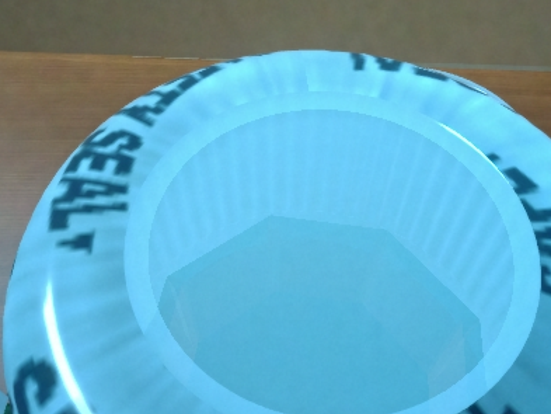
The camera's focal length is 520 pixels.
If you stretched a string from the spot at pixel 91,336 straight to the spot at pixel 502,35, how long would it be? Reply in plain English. The distance is about 46 cm.
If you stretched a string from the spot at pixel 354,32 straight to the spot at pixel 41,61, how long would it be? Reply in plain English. The distance is about 28 cm.
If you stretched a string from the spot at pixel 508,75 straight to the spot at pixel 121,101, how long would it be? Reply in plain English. The distance is about 33 cm.
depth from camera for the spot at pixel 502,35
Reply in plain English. Close to 42 cm.
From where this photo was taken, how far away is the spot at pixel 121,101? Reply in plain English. The camera is 43 cm from the spot at pixel 121,101.
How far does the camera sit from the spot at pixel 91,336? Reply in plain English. Maybe 2 cm.
